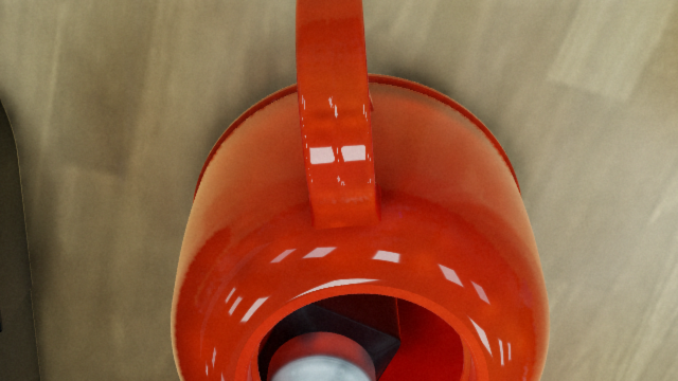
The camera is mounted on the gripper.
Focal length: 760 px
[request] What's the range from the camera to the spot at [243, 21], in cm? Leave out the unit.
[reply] 23
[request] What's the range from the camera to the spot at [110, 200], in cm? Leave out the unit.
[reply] 26
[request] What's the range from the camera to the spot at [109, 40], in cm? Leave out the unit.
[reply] 23
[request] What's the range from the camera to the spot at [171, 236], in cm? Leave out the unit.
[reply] 26
